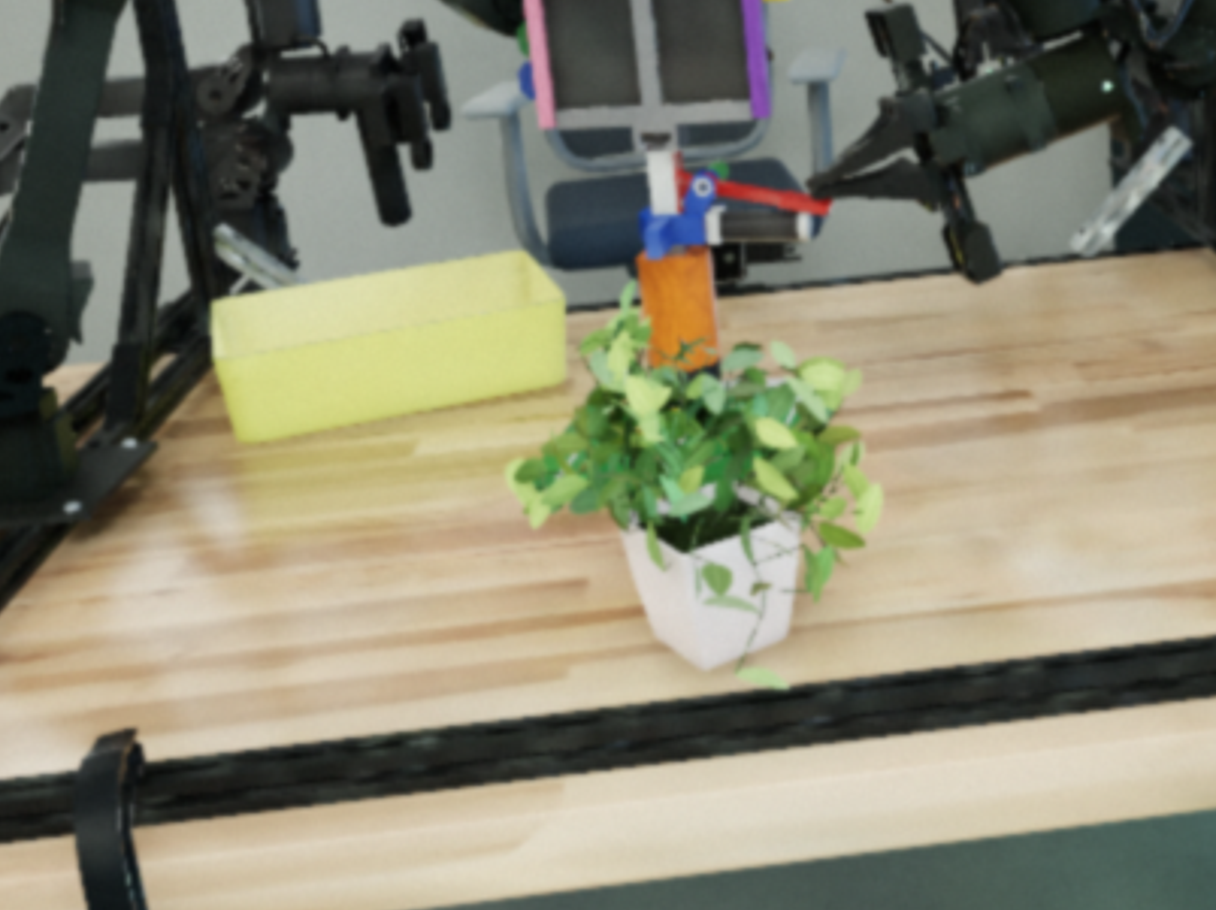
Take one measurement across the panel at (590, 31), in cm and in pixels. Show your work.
Physical size ~ 6.3 cm
Edge pixels: (529, 39), (631, 26)
Apparent size = sqrt((631 - 529)**2 + (39 - 26)**2) = 103 px
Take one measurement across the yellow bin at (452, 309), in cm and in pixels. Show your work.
Physical size ~ 24.2 cm
Edge pixels: (218, 374), (565, 316)
Apparent size = sqrt((565 - 218)**2 + (374 - 316)**2) = 352 px
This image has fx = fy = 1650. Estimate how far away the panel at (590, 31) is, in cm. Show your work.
Distance from the camera = focal length * physical size / apparent size = 1650 * 6.3 / 103 = 100.9 cm
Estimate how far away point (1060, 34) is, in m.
1.019
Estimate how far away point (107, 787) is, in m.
0.643
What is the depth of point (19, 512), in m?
1.003
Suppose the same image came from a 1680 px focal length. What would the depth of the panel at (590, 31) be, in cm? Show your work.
Distance from the camera = focal length * physical size / apparent size = 1680 * 6.3 / 103 = 102.8 cm
